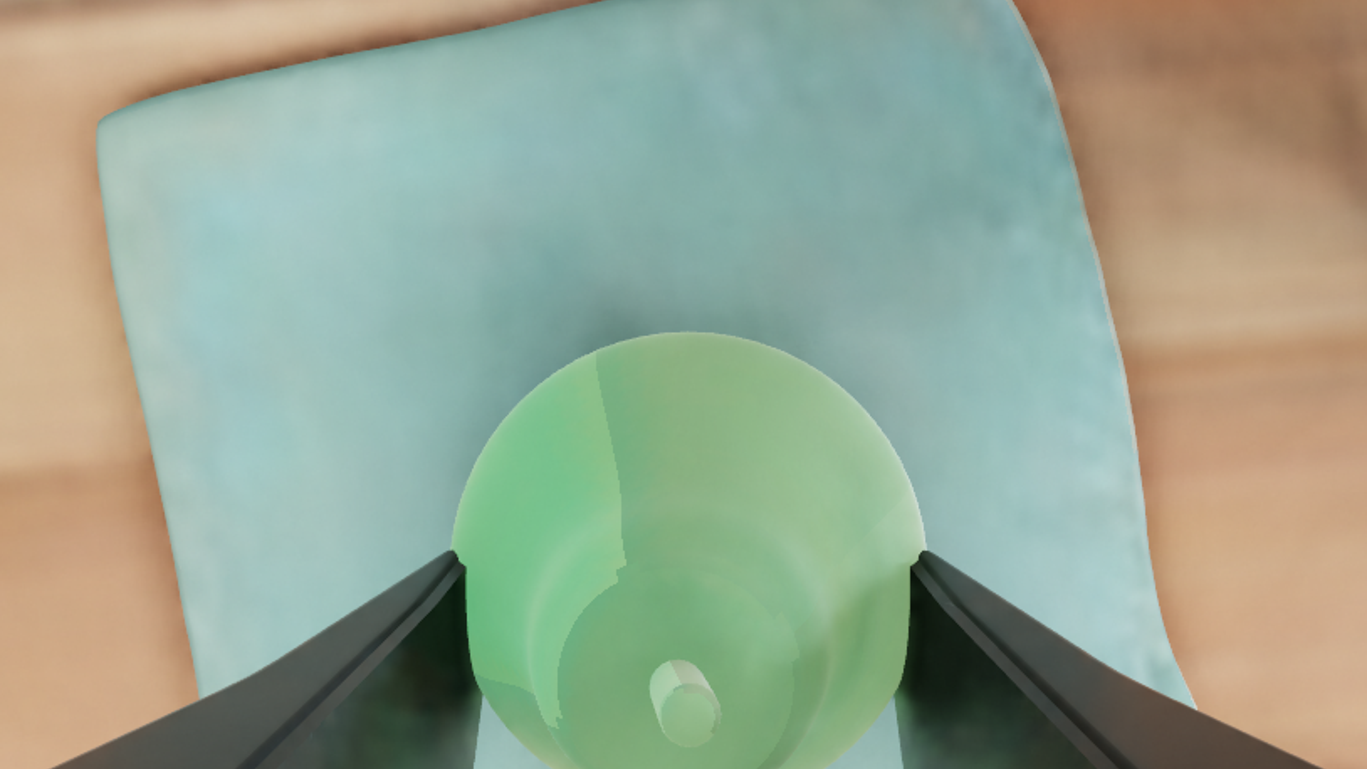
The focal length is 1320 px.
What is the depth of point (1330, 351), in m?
0.15
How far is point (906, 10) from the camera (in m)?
0.14
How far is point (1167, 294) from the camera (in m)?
0.15
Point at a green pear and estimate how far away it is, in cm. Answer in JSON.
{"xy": [642, 591], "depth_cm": 8.2}
